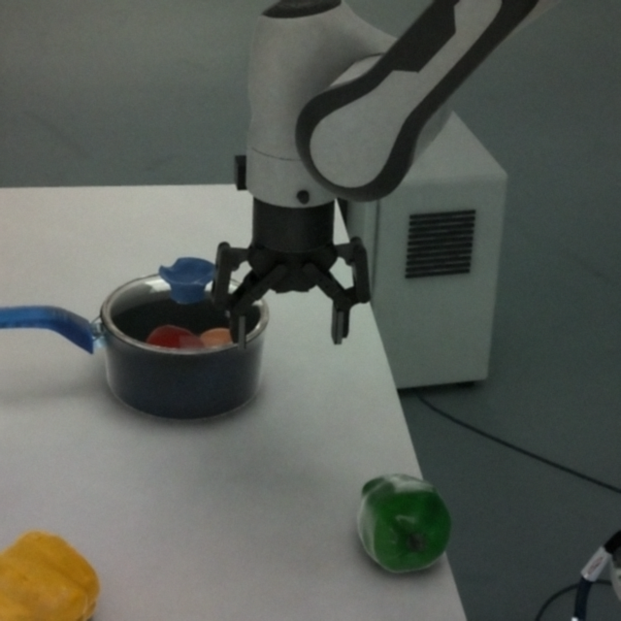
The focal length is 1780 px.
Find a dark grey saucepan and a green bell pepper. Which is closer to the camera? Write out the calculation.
Dark grey saucepan: at (212, 396), depth ≈ 179.3 cm
Green bell pepper: at (399, 539), depth ≈ 157.5 cm
Comparison: 157.5 < 179.3
Closer to the camera: green bell pepper
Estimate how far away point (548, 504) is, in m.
3.010
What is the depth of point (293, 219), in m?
1.590
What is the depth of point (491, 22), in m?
1.377
